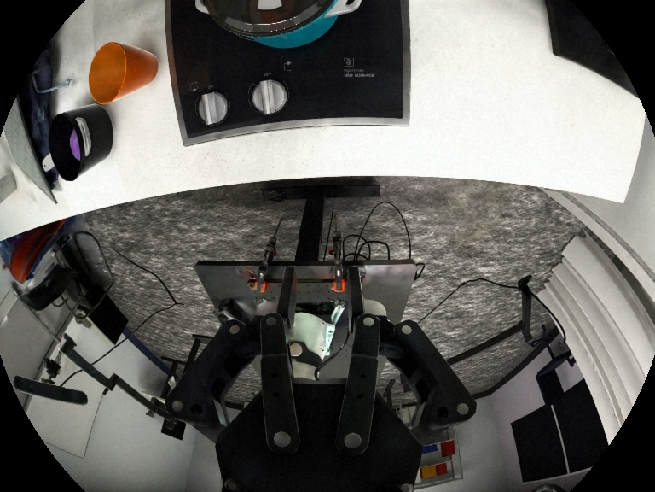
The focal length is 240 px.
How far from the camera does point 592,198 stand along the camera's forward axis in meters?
0.41

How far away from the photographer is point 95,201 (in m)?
0.32

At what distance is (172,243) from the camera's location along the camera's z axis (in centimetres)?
149.3

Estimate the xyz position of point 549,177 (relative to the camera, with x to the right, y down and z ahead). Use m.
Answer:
(0.383, -0.119, 0.271)

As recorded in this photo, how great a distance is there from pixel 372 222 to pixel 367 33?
3.934 feet

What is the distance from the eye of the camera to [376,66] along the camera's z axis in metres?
0.21

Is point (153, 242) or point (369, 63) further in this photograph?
point (153, 242)

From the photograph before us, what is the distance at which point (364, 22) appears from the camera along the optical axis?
0.586 feet

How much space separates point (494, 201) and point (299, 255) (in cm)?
127.7

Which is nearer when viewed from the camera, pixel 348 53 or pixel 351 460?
pixel 351 460

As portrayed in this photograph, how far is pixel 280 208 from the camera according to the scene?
132.3cm

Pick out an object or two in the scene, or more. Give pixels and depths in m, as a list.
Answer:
- stove knob (271, 91): 0.224 m
- blue pot (314, 32): 0.155 m
- orange cup (127, 74): 0.144 m

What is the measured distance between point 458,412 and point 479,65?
0.35 meters

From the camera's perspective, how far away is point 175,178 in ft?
0.99

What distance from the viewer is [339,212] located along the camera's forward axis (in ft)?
4.36

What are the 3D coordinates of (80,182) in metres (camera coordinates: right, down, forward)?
(-0.514, -0.132, 0.289)

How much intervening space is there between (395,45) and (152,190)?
0.41m

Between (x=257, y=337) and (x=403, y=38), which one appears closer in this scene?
(x=257, y=337)
